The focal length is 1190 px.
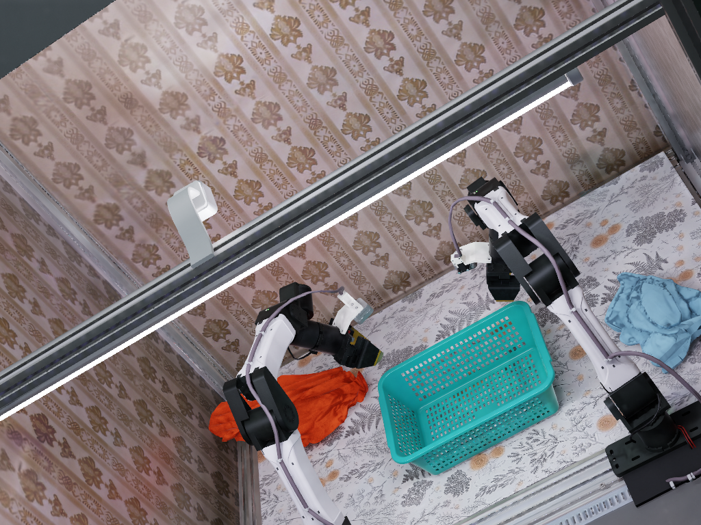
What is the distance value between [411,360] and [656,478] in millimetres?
591

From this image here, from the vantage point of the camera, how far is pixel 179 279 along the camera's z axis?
1.416 meters

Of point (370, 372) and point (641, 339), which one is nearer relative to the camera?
point (641, 339)

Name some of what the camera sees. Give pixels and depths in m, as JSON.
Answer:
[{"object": "teal plastic basket", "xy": [519, 310], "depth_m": 2.361}]

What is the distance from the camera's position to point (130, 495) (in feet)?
7.487

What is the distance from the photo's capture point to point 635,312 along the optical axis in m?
2.269

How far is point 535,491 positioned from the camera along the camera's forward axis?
2.152 m

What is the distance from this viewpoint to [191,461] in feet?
8.439

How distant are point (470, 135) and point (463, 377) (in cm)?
110.7

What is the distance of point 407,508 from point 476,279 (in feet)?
1.960

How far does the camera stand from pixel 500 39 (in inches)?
96.91

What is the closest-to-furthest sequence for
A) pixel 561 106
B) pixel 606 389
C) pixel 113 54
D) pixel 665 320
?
pixel 606 389 → pixel 665 320 → pixel 113 54 → pixel 561 106

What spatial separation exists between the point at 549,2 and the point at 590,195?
18.11 inches

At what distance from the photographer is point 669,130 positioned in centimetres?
258.2

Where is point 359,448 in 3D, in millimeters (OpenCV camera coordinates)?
(19, 389, 2492)

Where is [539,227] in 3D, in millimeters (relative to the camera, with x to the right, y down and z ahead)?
(306, -57, 1923)

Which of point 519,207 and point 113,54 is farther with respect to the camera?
point 519,207

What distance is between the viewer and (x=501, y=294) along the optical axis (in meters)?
2.261
